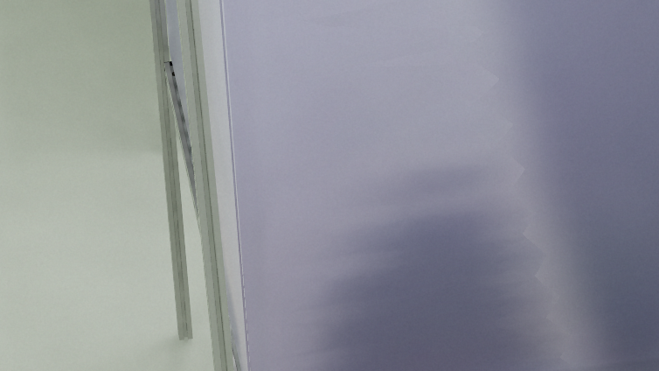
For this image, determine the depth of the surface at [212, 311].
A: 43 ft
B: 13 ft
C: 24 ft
B

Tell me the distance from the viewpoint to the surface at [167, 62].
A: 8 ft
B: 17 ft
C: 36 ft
B

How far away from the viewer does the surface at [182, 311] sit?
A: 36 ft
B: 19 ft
B

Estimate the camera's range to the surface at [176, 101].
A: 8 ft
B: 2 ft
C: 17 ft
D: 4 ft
C

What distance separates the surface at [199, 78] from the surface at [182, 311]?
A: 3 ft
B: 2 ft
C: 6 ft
C

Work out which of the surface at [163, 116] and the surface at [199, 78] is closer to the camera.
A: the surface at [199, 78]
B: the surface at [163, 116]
A

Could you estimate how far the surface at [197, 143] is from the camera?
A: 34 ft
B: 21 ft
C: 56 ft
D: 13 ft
D

